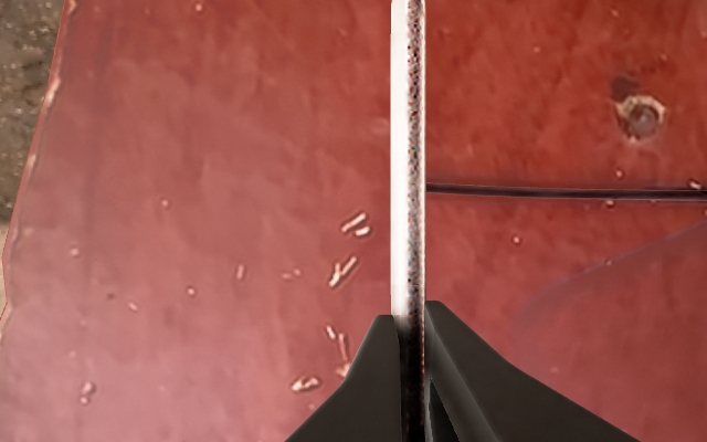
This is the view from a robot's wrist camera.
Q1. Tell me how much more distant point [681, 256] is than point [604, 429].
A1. About 6.4 inches

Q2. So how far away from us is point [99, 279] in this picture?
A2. About 8.4 inches

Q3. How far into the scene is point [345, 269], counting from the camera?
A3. About 8.7 inches

